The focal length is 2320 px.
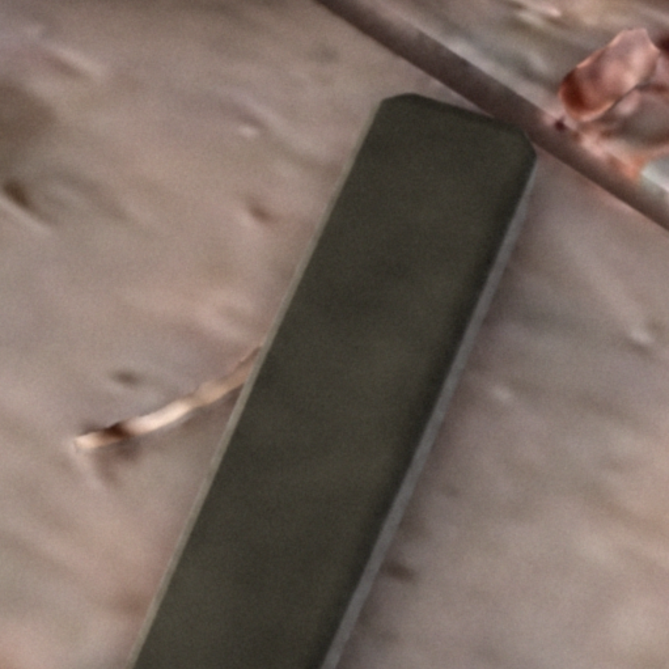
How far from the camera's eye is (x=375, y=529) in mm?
336

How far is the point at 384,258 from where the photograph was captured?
1.203ft

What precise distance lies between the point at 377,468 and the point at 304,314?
0.100 feet

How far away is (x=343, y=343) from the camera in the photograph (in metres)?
0.355

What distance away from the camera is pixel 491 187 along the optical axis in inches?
14.90

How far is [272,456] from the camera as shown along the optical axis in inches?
13.42

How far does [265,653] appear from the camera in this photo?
0.320m

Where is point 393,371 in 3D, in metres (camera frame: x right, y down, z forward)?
(0.009, 0.006, 0.353)

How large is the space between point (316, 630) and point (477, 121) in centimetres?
10.5

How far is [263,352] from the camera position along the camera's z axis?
0.354 metres

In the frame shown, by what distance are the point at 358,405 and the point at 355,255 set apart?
30 mm

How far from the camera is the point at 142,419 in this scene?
0.368 metres

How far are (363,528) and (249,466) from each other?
0.019 metres

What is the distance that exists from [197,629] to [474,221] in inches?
3.50

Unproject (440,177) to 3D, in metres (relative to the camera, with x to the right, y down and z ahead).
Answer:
(0.017, -0.026, 0.379)

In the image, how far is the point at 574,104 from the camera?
0.421 metres

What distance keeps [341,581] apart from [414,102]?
9.7 cm

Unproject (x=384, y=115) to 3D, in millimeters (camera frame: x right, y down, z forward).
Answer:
(8, -36, 387)
